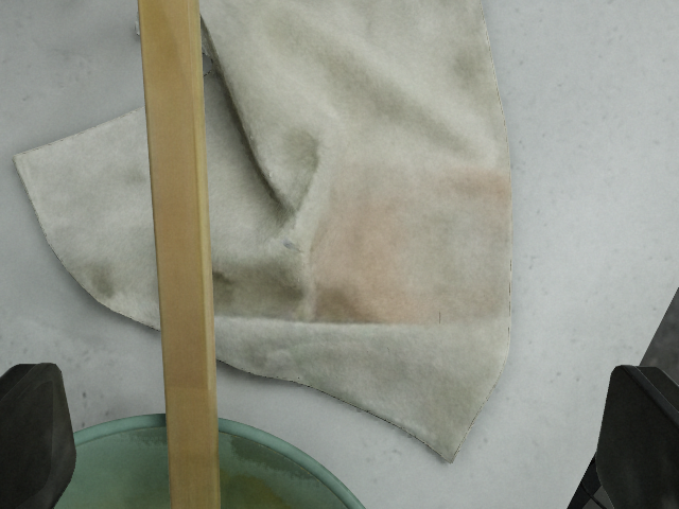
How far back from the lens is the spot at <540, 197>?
11.9 in.
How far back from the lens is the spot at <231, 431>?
7.1 in.
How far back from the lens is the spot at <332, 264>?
10.6 in.
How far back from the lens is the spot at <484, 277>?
11.2 in.
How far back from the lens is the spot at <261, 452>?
7.7 in.
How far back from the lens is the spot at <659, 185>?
12.1 in.
